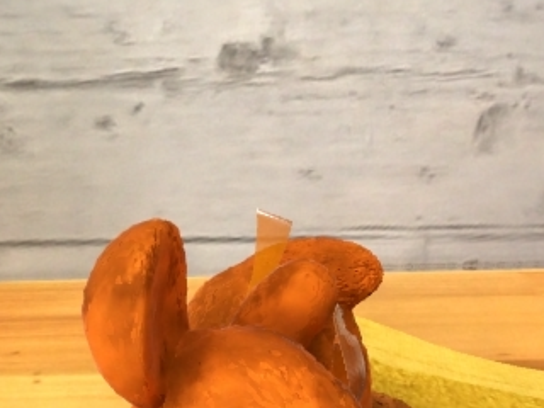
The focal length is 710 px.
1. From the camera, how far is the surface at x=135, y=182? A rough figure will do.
22 cm
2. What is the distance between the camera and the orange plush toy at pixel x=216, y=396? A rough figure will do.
9 cm
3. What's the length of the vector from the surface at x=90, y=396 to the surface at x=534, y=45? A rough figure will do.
16 cm
